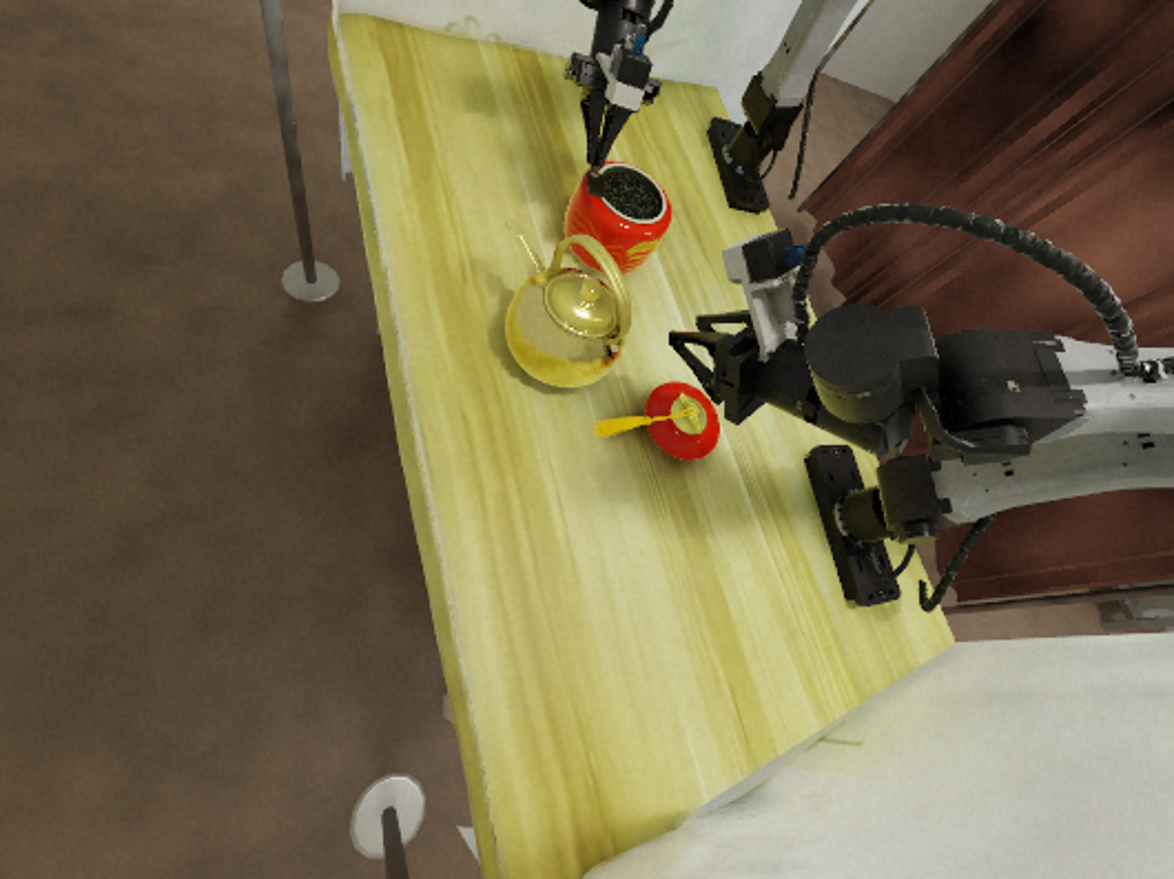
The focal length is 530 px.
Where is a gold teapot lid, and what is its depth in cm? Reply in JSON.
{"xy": [579, 295], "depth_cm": 53.0}
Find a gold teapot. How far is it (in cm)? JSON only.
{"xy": [532, 333], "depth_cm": 52.9}
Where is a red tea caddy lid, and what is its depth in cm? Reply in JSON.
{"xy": [683, 421], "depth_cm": 62.3}
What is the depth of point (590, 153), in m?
0.606
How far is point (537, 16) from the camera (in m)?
0.803
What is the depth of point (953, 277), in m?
1.704
